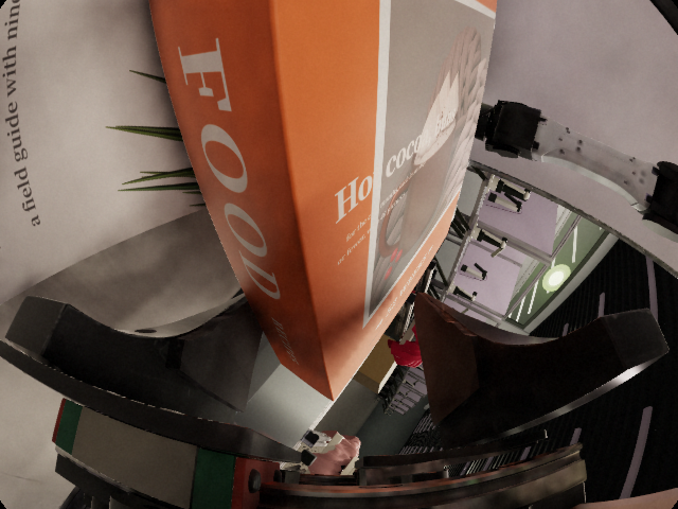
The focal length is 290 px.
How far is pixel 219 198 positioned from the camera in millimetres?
69

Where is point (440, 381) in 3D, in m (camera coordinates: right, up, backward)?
(0.041, -0.052, -0.106)

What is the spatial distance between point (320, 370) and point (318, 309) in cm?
5.2

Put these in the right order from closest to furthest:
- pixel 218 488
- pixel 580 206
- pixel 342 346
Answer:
pixel 218 488 → pixel 342 346 → pixel 580 206

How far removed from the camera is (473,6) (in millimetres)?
80

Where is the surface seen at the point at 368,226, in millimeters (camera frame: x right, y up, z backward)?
(8, 8, -83)

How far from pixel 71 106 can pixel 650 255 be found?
1114 mm

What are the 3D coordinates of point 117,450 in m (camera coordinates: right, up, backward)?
(-0.025, -0.022, -0.020)

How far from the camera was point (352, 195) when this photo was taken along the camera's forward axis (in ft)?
0.22

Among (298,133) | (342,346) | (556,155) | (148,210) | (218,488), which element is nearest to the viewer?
(218,488)

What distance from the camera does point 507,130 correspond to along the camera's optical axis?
0.34 m

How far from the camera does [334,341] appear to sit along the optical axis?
105 mm

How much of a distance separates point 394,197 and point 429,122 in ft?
0.10

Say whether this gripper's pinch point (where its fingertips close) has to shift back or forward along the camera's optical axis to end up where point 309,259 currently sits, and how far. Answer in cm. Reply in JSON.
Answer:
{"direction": "back", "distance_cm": 7.8}

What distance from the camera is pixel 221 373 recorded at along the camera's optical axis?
0.09 m

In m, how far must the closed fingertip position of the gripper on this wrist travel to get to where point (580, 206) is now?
0.85

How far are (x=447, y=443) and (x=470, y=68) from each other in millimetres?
169

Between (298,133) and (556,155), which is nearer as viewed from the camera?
(298,133)

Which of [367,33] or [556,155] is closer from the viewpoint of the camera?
[367,33]

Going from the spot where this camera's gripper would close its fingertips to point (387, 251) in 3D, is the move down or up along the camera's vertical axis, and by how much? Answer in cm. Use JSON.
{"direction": "up", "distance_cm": 1.8}

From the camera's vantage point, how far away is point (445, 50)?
75 millimetres

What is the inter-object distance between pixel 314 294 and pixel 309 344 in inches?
1.37

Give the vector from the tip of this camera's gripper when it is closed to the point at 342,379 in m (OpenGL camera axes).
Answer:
(0.003, -0.050, -0.003)

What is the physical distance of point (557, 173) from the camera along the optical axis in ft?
1.99

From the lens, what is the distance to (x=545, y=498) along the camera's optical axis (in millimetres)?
21

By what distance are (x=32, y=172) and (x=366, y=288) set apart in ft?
0.36

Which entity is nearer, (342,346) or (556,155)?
(342,346)
